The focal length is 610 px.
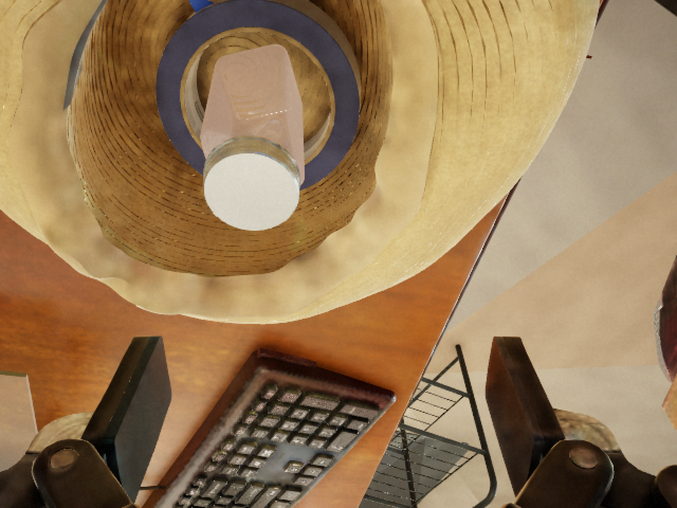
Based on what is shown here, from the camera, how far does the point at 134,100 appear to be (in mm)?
344

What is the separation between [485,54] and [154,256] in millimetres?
200

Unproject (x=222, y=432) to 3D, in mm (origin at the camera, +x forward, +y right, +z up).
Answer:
(524, -100, -153)

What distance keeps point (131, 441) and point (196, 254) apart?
22.0cm

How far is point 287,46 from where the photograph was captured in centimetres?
33.3

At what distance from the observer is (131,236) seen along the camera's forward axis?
328mm

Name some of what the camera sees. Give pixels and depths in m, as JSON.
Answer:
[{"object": "black wire rack", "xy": [474, 407], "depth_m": 1.517}, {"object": "black keyboard", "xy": [245, 449], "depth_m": 0.539}, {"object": "blue tape roll", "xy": [333, 144], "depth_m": 0.329}]

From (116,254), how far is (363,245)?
12.1 cm

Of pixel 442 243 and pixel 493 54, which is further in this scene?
pixel 442 243

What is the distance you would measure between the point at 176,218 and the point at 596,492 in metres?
0.291

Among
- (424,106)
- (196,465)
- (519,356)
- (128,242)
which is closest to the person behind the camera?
(519,356)

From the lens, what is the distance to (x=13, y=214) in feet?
0.961

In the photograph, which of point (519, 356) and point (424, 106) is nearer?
point (519, 356)

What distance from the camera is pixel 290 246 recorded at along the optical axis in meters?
0.359

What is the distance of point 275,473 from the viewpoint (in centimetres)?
58.3

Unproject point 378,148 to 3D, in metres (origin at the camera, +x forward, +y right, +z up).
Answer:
(0.336, 0.022, 0.058)

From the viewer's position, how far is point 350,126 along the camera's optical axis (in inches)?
12.68

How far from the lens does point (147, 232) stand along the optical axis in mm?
339
